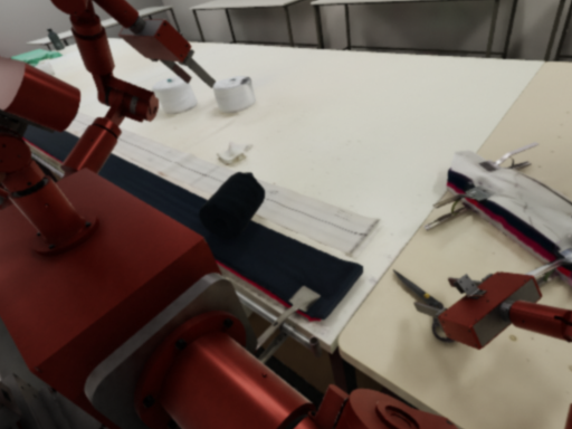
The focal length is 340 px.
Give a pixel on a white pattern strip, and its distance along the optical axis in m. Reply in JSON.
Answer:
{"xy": [326, 226], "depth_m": 1.003}

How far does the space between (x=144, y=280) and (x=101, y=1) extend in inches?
24.51

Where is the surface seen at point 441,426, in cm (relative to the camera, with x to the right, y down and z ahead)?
(11.2, 15.1, 23.9)

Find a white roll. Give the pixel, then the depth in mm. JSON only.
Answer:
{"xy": [180, 98], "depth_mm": 1912}

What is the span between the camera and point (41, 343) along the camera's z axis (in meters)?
0.290

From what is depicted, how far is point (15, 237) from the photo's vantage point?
0.421 m

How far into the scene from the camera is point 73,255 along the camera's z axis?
0.373 m

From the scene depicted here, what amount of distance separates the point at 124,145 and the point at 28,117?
158.2 cm

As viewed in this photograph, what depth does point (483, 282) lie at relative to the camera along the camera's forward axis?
64.1cm

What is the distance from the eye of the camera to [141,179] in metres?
1.385

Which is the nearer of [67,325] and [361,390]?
[361,390]

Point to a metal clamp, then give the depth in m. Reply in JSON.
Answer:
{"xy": [302, 296], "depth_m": 0.807}

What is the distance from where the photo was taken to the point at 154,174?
4.581 feet

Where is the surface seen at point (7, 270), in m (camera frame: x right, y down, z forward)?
(-0.288, 0.059, 0.374)

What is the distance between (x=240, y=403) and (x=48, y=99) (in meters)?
0.285

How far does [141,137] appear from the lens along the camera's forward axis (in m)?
1.777

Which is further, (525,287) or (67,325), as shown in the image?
(525,287)

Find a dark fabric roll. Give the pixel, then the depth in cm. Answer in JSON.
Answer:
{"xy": [235, 217], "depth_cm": 92.7}

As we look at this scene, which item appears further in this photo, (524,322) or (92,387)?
(524,322)

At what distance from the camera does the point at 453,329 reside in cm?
56.7

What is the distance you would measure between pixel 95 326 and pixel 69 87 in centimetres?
20.3
